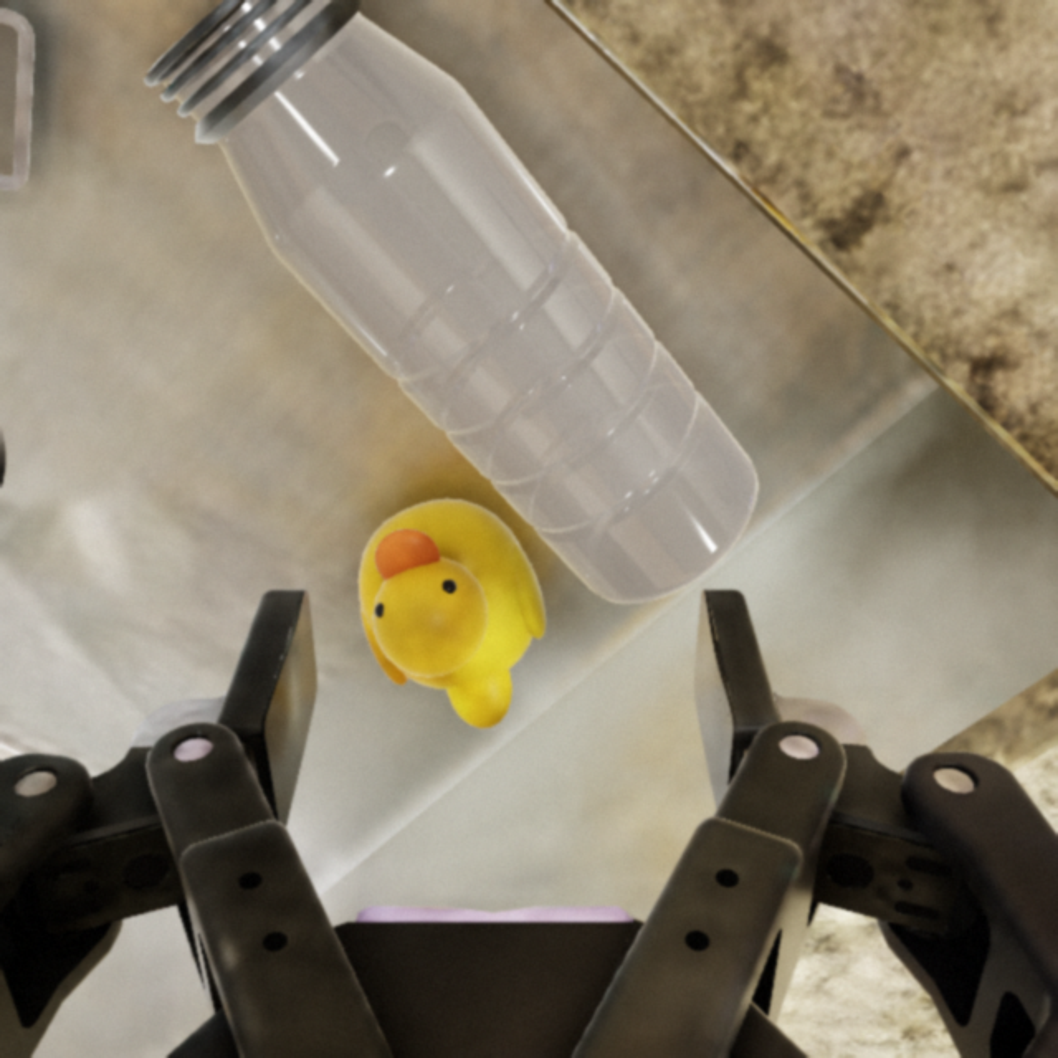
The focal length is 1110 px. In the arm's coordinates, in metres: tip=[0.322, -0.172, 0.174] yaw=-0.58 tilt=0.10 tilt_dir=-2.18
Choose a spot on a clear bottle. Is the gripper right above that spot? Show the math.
Clear bottle: pixel (572, 394)
Going straight down, the gripper lands at: (513, 322)
Gap right in the picture: about 0.016 m
Gap up in the picture: about -0.021 m
Picture right, in the arm's axes = (cos(yaw), sin(yaw)) = (cos(-0.58), sin(-0.58)) = (0.836, -0.548)
Picture up, in the arm's axes = (-sin(yaw), cos(yaw)) = (0.548, 0.836)
Move = gap right * picture right + gap up * picture up = 0.016 * (0.836, -0.548) + (-0.021) * (0.548, 0.836) = (0.002, -0.026) m
New position = tip + move = (0.322, -0.172) + (0.002, -0.026) = (0.324, -0.198) m
Length of the move = sqrt(0.002^2 + (-0.026)^2) = 0.026 m
Lined up (within 0.02 m)? 0.026 >= 0.02, so no
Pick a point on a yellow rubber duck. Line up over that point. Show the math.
Yellow rubber duck: pixel (488, 602)
Going straight down, the gripper lands at: (513, 322)
Gap right in the picture: about -0.010 m
Gap up in the picture: about -0.114 m
Picture right, in the arm's axes = (cos(yaw), sin(yaw)) = (cos(-0.58), sin(-0.58)) = (0.836, -0.548)
Picture up, in the arm's axes = (-sin(yaw), cos(yaw)) = (0.548, 0.836)
Move = gap right * picture right + gap up * picture up = -0.010 * (0.836, -0.548) + (-0.114) * (0.548, 0.836) = (-0.071, -0.090) m
New position = tip + move = (0.322, -0.172) + (-0.071, -0.090) = (0.251, -0.262) m
Length of the move = sqrt((-0.071)^2 + (-0.090)^2) = 0.115 m
Lined up before moving (within 0.02 m)? 0.115 >= 0.02, so no
